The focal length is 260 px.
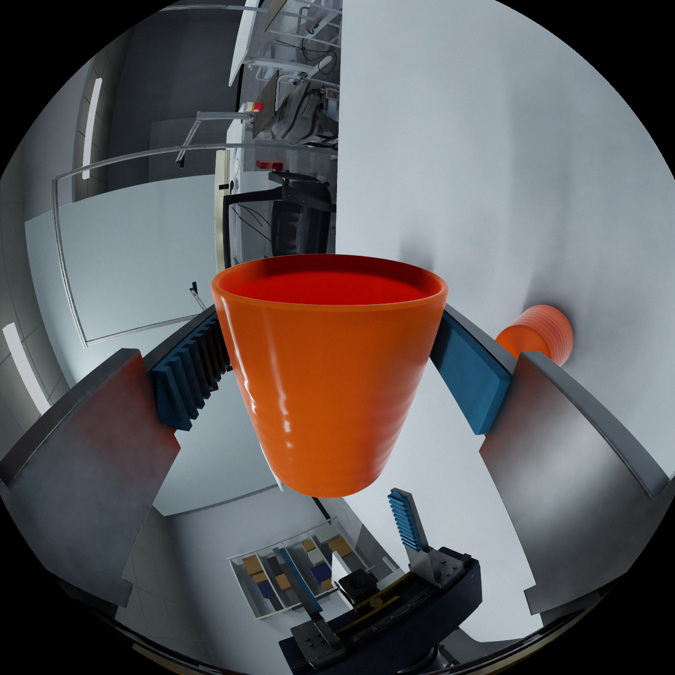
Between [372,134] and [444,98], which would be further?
[372,134]

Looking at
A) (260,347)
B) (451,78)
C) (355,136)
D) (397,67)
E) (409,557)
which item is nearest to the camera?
(260,347)

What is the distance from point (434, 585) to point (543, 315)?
233mm

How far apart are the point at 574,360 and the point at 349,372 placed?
258 mm

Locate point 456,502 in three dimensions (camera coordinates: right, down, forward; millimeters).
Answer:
(201, 278, 339)

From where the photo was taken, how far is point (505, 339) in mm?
173

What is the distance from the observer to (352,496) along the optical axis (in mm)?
722

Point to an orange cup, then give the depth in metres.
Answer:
[365, 343], 0.048 metres

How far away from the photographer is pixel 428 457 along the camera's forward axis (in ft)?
1.267

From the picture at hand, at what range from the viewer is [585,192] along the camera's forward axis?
124 mm

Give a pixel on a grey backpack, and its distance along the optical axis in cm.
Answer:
(304, 116), 82.7 cm

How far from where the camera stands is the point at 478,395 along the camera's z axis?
0.159ft

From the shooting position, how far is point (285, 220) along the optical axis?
3.510ft

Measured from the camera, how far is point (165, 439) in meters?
0.044

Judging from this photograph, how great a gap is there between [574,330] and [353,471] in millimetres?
244

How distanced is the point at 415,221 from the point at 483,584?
2.198 ft

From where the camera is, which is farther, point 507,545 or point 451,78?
point 507,545

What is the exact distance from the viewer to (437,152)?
24.6 cm

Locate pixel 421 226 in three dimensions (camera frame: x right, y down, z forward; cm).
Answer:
(11.2, -14.8, 30.9)
